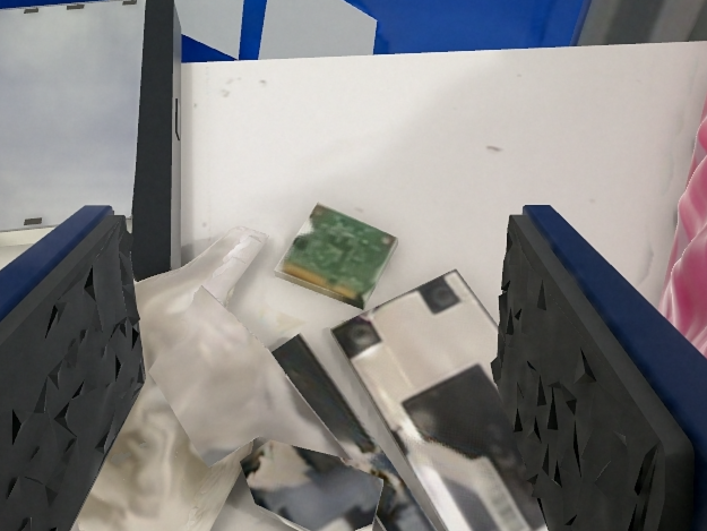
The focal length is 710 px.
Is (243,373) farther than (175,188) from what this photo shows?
No

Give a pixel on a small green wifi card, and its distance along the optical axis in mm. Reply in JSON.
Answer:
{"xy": [330, 260], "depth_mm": 209}

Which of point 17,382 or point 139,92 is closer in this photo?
point 17,382

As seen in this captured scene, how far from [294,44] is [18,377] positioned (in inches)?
10.46

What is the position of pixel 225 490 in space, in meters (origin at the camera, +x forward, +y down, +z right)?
(0.169, 0.053, -0.030)

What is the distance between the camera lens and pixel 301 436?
142 millimetres

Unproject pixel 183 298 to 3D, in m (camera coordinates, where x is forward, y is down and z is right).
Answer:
(0.178, 0.008, -0.042)

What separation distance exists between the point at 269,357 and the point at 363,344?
0.145ft

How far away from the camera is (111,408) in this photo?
8.7cm

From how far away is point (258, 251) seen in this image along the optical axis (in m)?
0.213

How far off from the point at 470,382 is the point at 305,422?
0.201ft

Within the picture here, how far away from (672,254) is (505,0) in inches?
5.42

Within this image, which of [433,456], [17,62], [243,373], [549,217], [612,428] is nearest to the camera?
[612,428]

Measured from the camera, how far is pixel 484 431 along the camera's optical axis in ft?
0.598

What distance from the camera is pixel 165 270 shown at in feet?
0.645

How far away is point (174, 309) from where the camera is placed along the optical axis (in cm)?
17.5

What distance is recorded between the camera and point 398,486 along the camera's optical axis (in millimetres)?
173

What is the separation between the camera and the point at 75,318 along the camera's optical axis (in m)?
0.075
